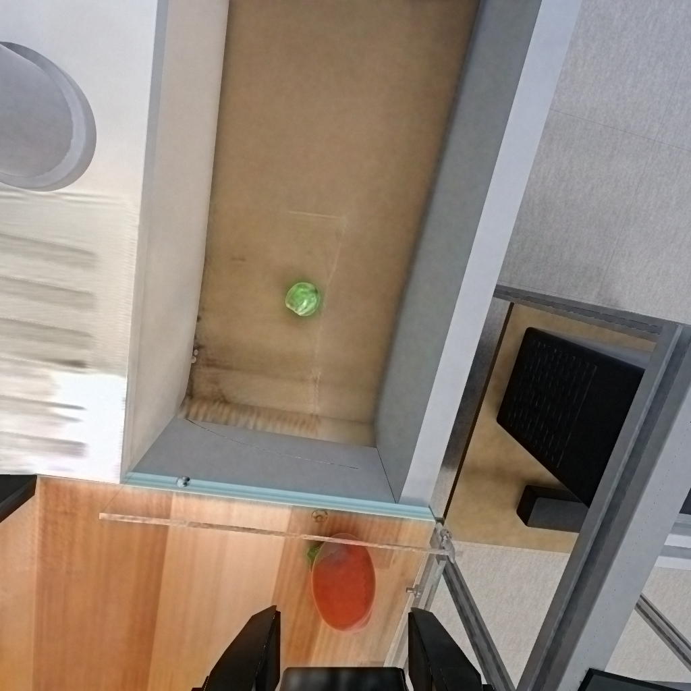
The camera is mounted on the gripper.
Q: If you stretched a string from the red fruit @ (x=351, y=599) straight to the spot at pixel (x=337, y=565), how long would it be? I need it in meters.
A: ~0.015 meters
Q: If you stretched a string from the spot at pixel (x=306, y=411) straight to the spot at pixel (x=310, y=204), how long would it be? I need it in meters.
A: ~0.155 meters
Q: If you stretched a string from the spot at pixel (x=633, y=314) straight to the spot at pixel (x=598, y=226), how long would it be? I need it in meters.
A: ~0.491 meters
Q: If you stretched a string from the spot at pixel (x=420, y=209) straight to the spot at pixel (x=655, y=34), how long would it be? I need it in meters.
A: ~0.743 meters
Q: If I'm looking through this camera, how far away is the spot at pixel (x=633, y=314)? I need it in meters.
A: Roughly 0.337 meters.
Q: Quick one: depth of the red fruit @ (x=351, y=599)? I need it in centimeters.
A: Depth: 17.3 centimeters.
